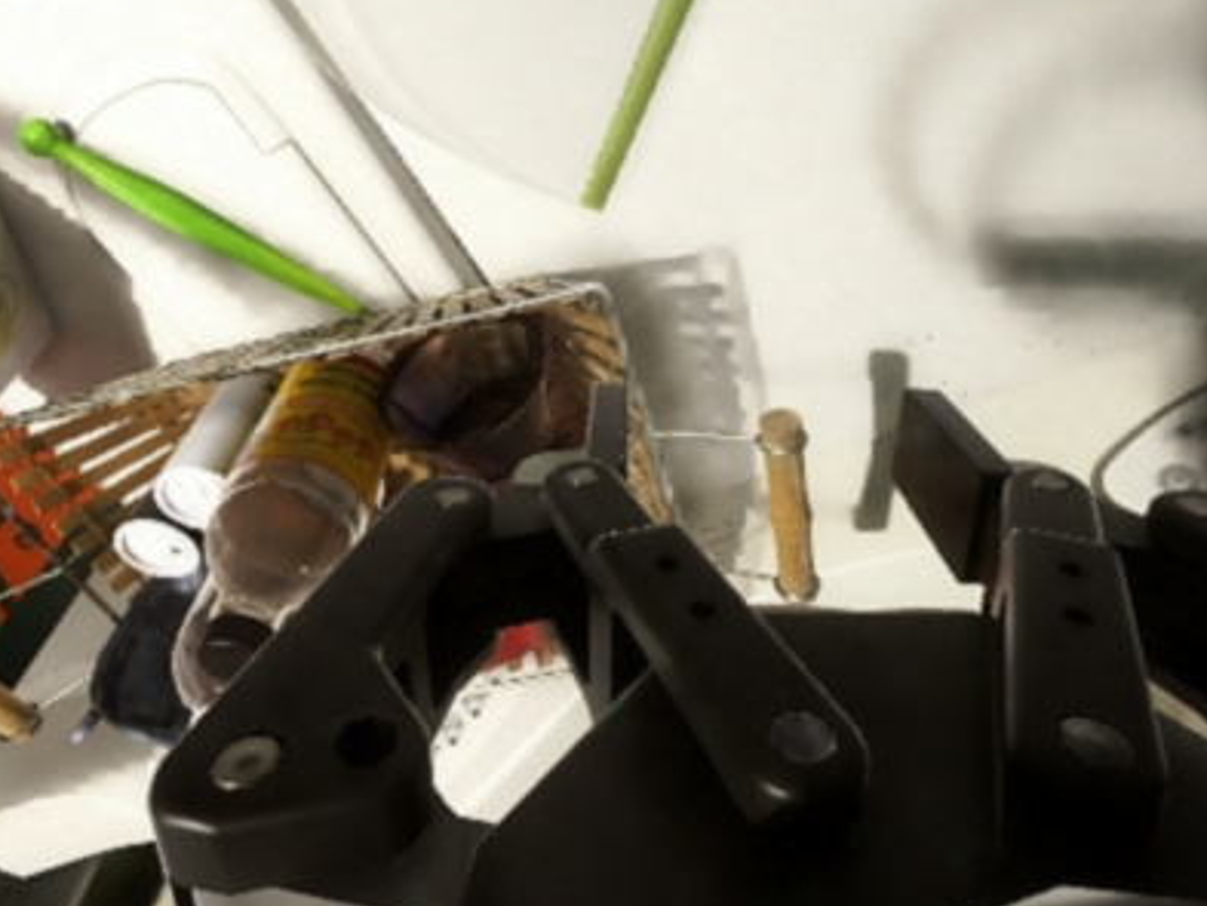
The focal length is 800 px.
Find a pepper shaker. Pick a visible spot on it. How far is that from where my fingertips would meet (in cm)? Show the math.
Where the fingertips would meet: pixel (763, 420), depth ≈ 17.0 cm
Pepper shaker: pixel (164, 551), depth ≈ 41.5 cm
Ahead = object depth − fingertip depth = 41.5 − 17.0 = 24.5 cm
Right of the fingertips ≈ -26.6 cm
Down from the fingertips ≈ 8.7 cm
Straight-line distance = √(ahead² + right² + down²) = √(24.5² + (-26.6)² + 8.7²) = 37.2 cm
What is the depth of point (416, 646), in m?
0.098
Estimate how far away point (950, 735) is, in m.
0.078
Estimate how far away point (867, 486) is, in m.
0.502
